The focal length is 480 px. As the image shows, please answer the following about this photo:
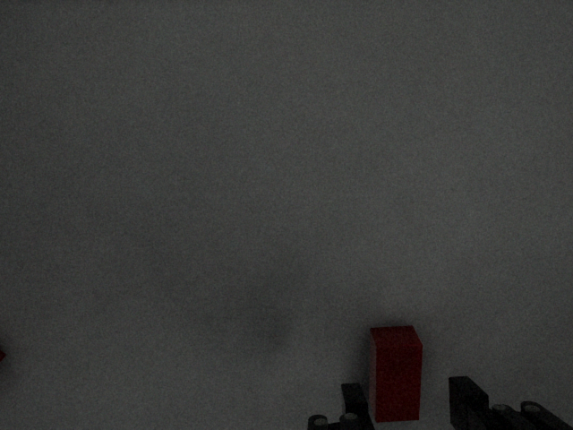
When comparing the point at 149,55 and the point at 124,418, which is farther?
the point at 124,418

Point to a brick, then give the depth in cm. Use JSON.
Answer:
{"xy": [392, 370], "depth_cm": 20.7}

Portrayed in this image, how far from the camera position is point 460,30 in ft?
0.590

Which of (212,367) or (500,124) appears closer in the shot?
(500,124)

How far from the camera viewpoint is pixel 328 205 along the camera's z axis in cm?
20.0

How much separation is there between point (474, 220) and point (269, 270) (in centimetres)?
8.9

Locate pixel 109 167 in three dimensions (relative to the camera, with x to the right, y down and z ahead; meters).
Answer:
(-0.070, -0.019, 0.193)

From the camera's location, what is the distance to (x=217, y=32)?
17.8 cm

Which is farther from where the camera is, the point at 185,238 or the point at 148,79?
the point at 185,238

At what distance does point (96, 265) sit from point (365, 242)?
0.115 m

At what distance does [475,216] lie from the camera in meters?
0.203

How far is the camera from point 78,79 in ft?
0.595

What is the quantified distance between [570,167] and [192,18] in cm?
16.0

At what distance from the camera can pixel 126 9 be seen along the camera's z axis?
0.174 metres

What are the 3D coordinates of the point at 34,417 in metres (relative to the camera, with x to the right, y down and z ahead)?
(-0.119, 0.096, 0.229)

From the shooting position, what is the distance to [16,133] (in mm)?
187

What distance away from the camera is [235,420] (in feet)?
0.766

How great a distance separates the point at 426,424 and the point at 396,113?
15.2 centimetres
